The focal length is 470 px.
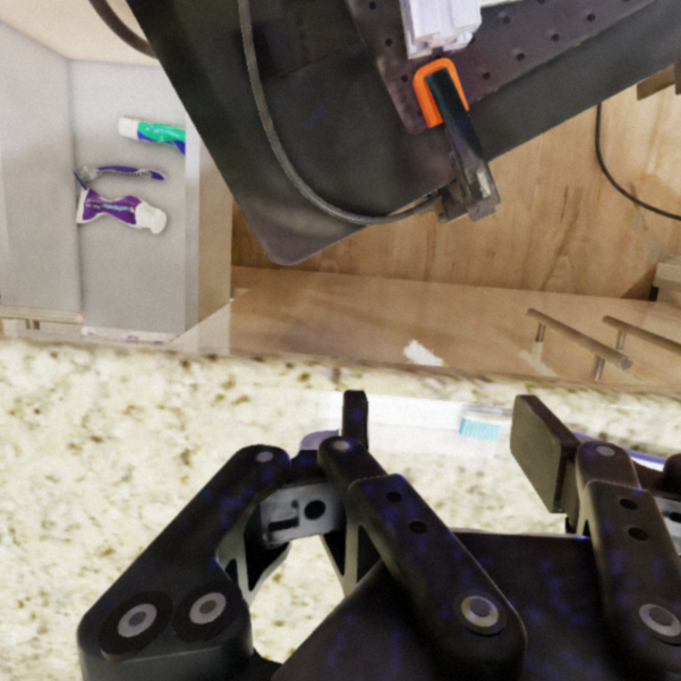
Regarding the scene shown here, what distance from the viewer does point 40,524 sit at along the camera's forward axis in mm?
307

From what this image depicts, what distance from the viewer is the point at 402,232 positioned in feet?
3.500

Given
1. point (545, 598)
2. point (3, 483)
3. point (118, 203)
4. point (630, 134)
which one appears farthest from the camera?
point (630, 134)

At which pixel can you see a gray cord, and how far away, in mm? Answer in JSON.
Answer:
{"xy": [334, 212], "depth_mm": 340}

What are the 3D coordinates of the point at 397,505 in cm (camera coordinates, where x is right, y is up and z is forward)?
(1.0, -3.0, 8.7)

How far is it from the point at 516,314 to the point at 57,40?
27.49 inches

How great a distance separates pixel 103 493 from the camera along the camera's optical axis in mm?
300

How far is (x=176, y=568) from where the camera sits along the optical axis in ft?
0.252

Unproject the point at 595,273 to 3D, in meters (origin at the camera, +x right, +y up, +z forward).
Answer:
(0.588, 0.154, 1.077)

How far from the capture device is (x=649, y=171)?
1019 mm

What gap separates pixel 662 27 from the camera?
325 mm

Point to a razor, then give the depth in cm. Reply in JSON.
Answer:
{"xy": [124, 171], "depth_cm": 65.8}

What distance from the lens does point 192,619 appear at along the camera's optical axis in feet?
0.222

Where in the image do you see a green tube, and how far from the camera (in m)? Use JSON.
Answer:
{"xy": [160, 132], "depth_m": 0.638}

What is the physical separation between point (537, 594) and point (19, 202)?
682 mm

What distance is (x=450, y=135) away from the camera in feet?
1.031

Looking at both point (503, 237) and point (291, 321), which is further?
point (503, 237)

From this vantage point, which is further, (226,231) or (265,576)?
(226,231)

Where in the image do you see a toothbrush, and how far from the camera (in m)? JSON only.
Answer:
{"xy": [478, 427], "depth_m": 0.268}

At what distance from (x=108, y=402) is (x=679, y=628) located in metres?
0.288

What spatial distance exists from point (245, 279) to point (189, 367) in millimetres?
565
